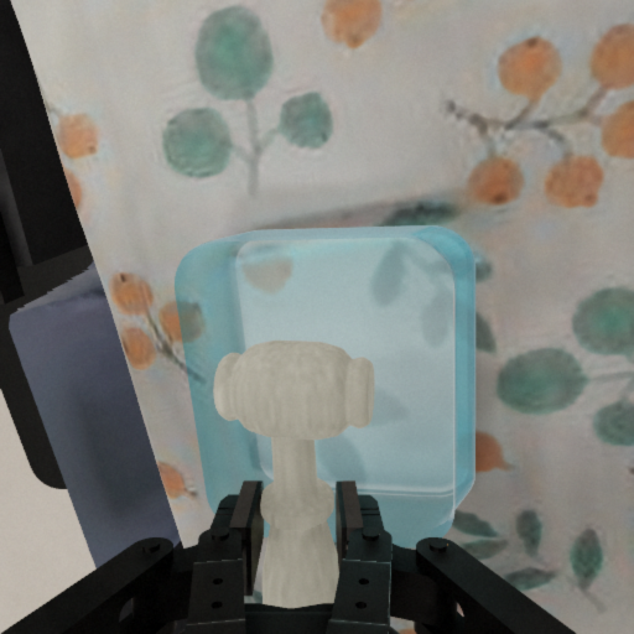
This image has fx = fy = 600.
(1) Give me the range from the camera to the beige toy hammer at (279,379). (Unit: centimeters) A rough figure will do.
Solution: 18 cm
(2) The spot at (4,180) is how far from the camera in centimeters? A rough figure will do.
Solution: 29 cm
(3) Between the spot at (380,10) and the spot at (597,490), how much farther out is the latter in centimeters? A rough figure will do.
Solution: 5 cm
